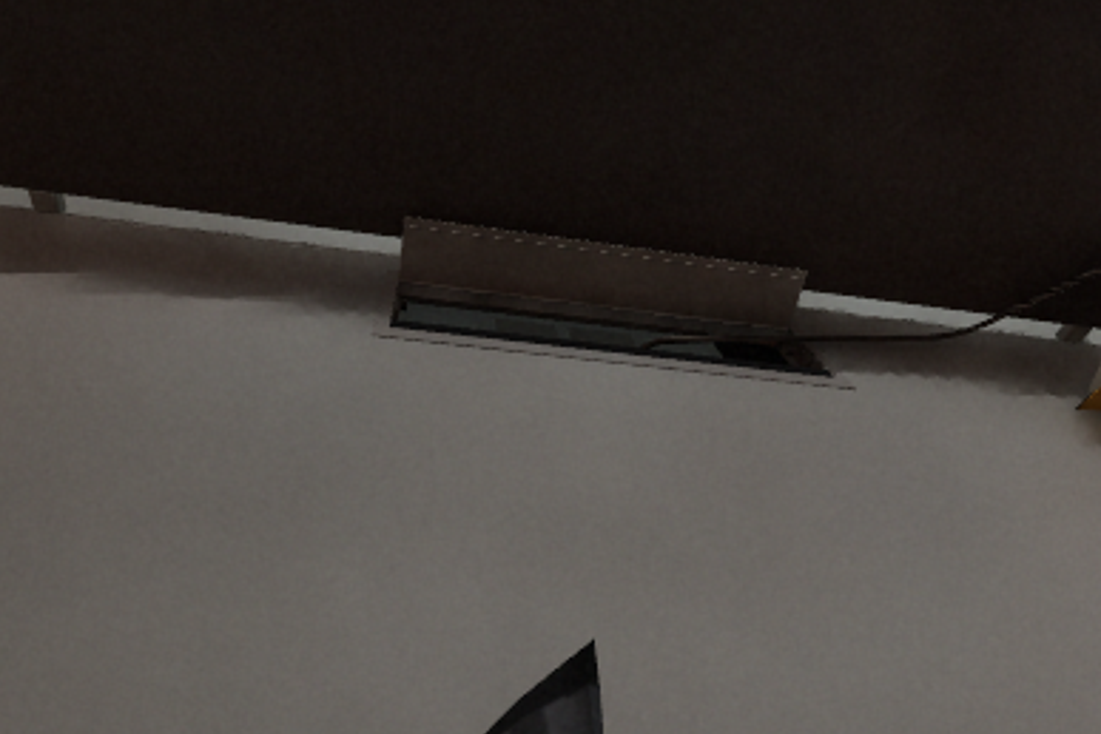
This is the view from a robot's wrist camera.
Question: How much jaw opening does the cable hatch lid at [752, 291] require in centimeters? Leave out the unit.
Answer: 6.4

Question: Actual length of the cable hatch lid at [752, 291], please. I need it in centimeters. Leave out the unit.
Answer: 36.9

